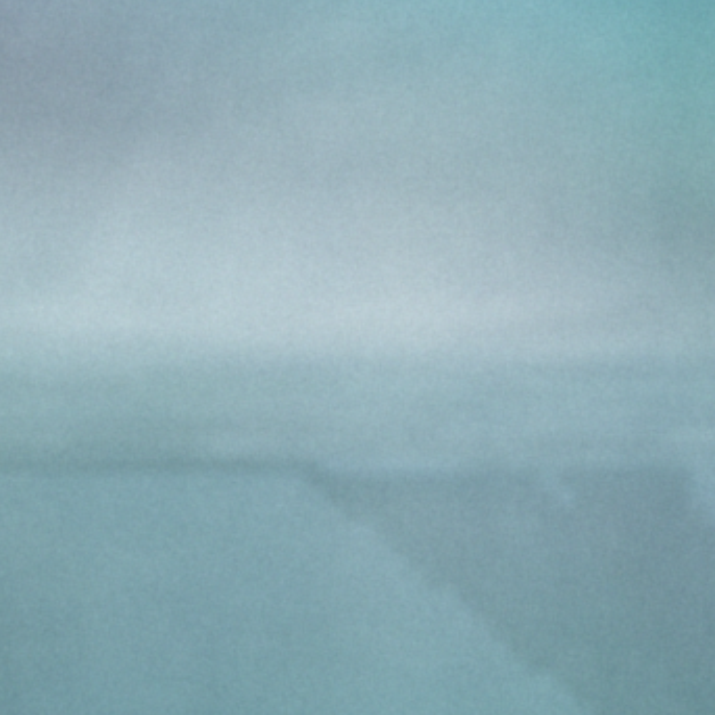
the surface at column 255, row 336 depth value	0.11m
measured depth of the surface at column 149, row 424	0.11m
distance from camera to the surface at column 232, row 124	0.12m
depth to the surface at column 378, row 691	0.11m
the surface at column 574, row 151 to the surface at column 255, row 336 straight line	0.04m
